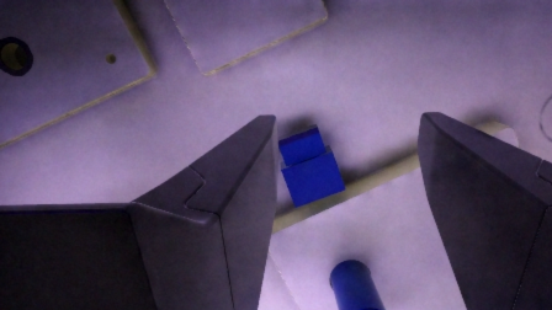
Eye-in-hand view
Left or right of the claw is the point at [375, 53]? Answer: right
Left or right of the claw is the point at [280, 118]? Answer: left
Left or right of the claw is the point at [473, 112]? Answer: right
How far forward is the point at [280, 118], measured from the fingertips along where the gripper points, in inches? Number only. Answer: 2.6
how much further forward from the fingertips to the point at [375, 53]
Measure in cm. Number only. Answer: 7.5
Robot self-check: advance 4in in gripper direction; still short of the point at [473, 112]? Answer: Nope
